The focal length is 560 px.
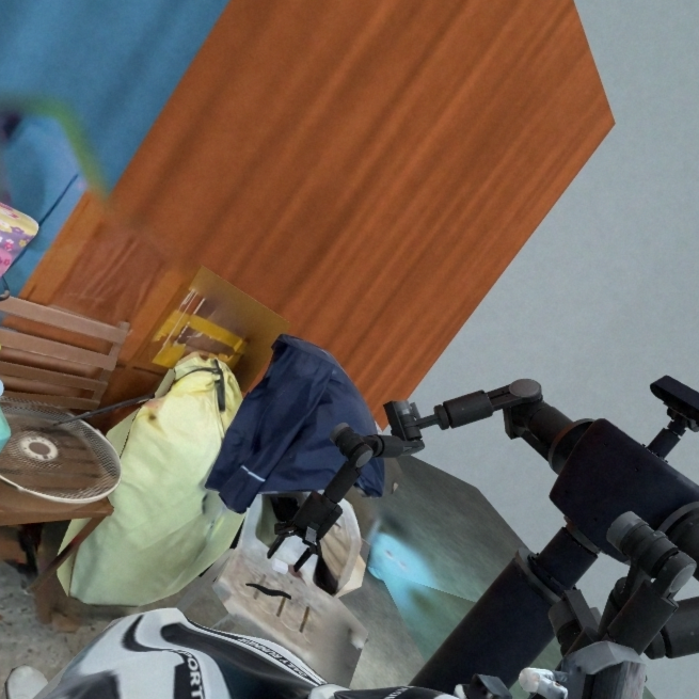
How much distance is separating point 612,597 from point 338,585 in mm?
771

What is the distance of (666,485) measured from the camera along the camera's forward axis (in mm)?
1221

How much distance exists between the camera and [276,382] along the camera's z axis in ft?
5.457

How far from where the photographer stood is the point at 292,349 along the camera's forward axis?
66.89 inches

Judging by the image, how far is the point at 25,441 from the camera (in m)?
1.336

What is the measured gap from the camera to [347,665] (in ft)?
4.106

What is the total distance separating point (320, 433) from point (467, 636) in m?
0.623

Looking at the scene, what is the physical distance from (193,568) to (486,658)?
2.648 ft

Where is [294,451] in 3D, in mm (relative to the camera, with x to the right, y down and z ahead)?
(-154, 283, 1562)

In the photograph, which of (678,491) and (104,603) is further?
(104,603)

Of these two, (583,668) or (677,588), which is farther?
(677,588)

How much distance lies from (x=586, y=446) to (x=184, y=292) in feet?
3.729

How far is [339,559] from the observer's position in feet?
5.106

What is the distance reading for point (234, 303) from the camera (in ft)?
5.629

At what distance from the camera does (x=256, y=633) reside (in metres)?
1.179

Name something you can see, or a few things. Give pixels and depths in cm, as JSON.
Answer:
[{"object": "wooden slatted chair", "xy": [44, 344], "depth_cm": 134.8}, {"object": "flat brown panel", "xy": [218, 327], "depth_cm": 172.6}]

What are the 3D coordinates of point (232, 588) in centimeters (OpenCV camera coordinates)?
(-25.4, 51.5, 122.9)

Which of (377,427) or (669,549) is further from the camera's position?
(377,427)
